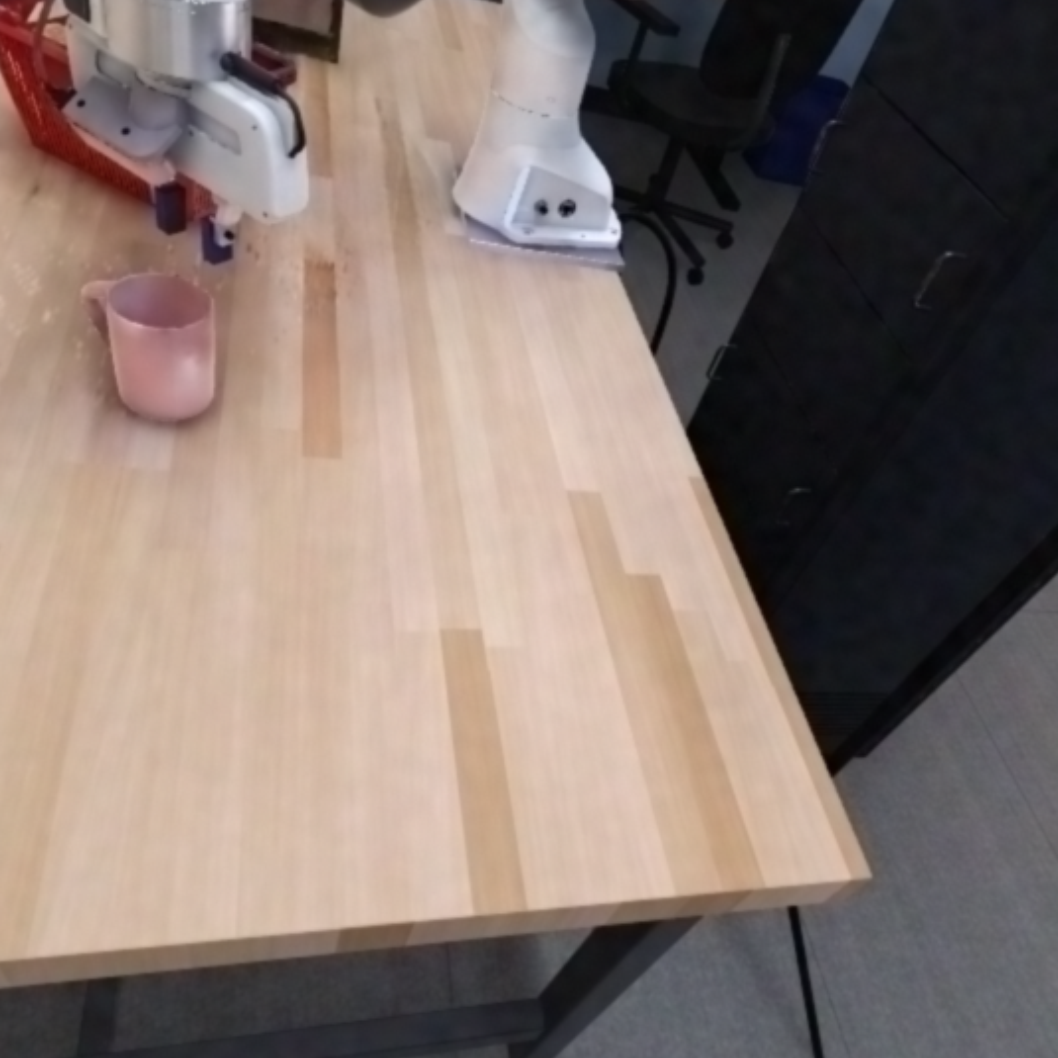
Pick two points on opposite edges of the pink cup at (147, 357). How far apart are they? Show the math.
Actual span ≈ 11.7 cm
Endpoints: (147, 272), (147, 417)
Apparent span = 417 - 272 = 145 px
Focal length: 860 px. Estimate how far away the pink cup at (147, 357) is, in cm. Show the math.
Depth = focal length * actual span / apparent span = 860 * 11.7 / 145 = 69.4 cm
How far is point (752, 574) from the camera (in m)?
1.200
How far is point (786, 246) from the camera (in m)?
1.160
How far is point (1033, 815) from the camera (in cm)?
171.4
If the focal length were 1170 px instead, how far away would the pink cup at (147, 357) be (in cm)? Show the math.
Depth = focal length * actual span / apparent span = 1170 * 11.7 / 145 = 94.4 cm
